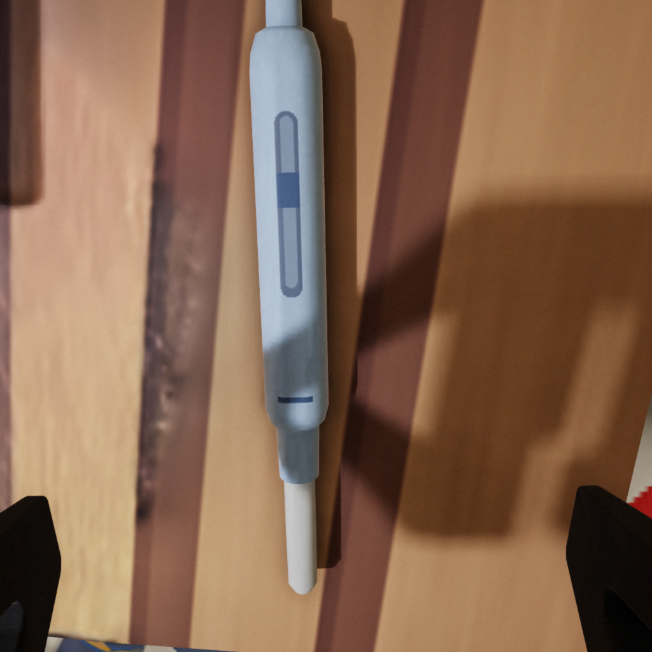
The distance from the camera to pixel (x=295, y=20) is 125 mm.
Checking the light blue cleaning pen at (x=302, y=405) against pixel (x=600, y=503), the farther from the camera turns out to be the light blue cleaning pen at (x=302, y=405).
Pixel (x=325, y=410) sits 147 mm from the camera.
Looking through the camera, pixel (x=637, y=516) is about 99 mm away.
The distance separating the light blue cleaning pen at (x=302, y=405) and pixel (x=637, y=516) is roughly 63 mm.
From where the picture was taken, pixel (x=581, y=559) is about 111 mm away.
